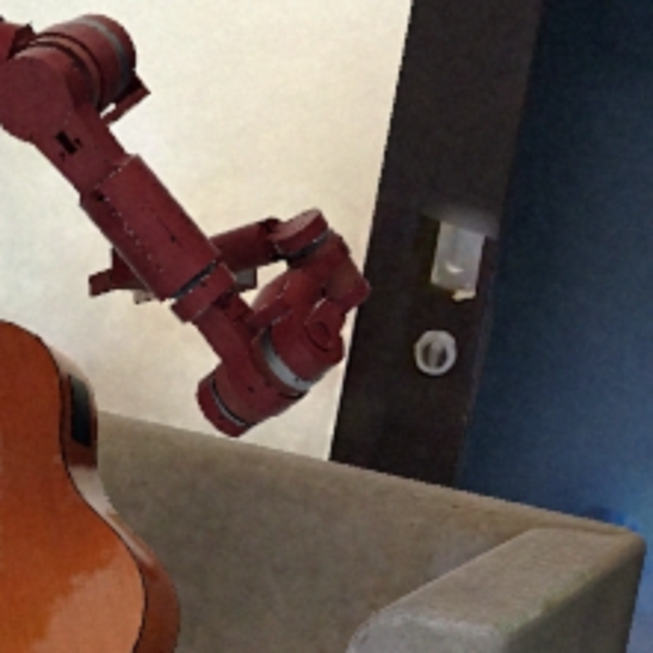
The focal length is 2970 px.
### Distance from the spot at (x=146, y=226) to the spot at (x=285, y=477)?
(A) 0.67 meters (B) 0.45 meters (C) 1.00 meters (D) 1.49 meters
C

### Please determine whether the spot at (x=158, y=551) is closer to the camera than the spot at (x=326, y=252).
(A) No (B) Yes
A

### distance from camera to the spot at (x=285, y=477)?
(A) 5.75 meters (B) 3.67 meters
B

### Out of the spot at (x=33, y=438) and the spot at (x=146, y=226), which one is the farther away?
(A) the spot at (x=146, y=226) (B) the spot at (x=33, y=438)
B

### How far from the camera would you say the spot at (x=438, y=601) is?
(A) 2.99 meters (B) 1.53 meters (C) 5.85 meters
A

